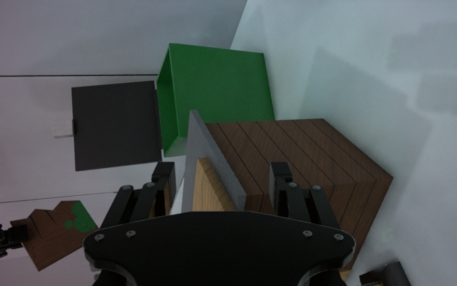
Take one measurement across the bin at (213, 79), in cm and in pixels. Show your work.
Physical size ≈ 25.5 cm
Edge pixels: (73, 140), (265, 64)
Size in the image = √((265 - 73)² + (140 - 64)²) = 206 px
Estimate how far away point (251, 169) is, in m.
0.227
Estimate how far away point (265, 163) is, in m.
0.234
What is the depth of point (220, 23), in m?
0.471
